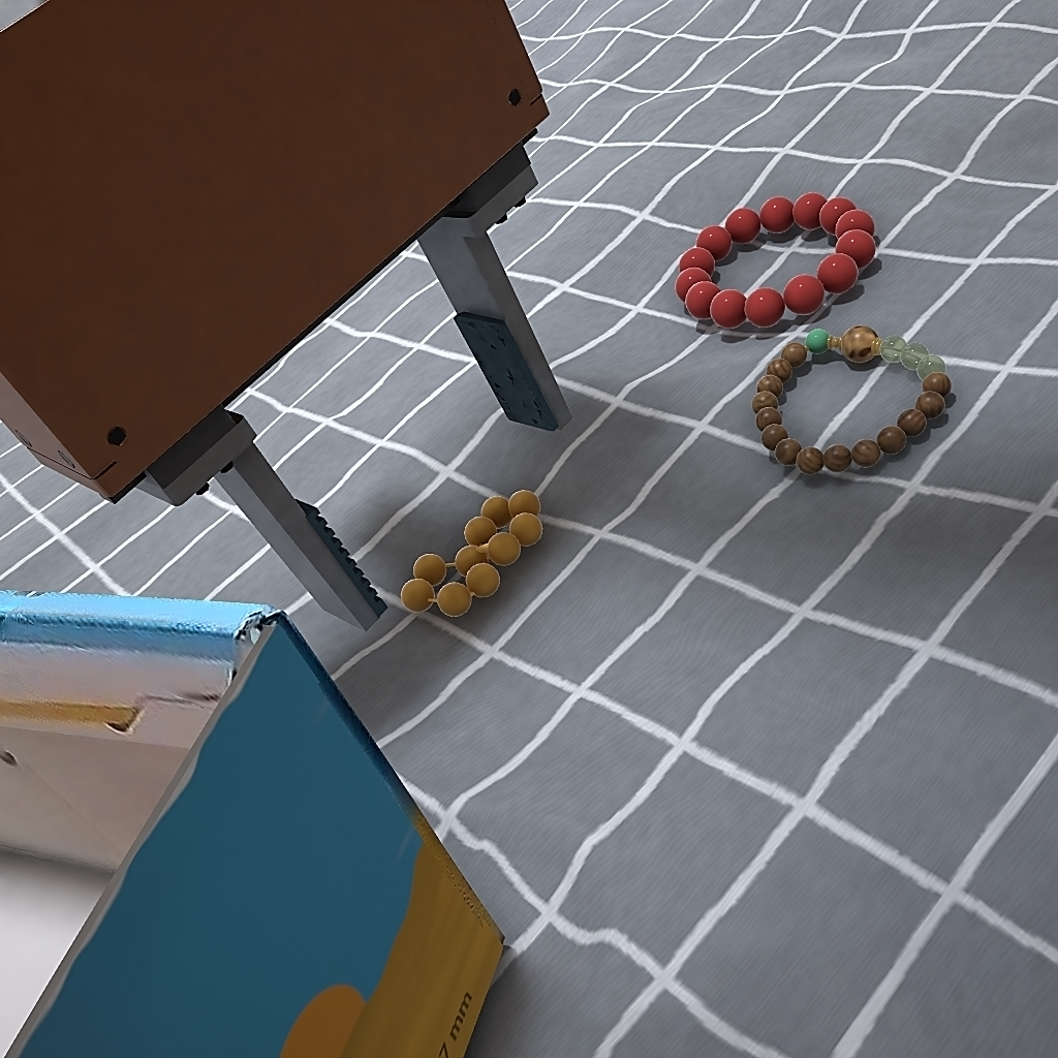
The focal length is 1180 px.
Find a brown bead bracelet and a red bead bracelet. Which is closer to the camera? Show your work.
Brown bead bracelet: pixel (817, 342), depth ~ 37.5 cm
Red bead bracelet: pixel (704, 293), depth ~ 41.6 cm
Depths: 37.5 < 41.6
Answer: brown bead bracelet
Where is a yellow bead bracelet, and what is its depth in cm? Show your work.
Pixel: (487, 579)
Opposite edges: (414, 611), (540, 504)
Size in the image = sqrt((540 - 414)**2 + (611 - 504)**2) = 165 px
Real size ~ 5.2 cm
Depth = focal length * real size / size in the image = 1180 * 5.2 / 165 = 37.2 cm
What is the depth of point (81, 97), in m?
0.240
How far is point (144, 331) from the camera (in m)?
0.260
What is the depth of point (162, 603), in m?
0.212
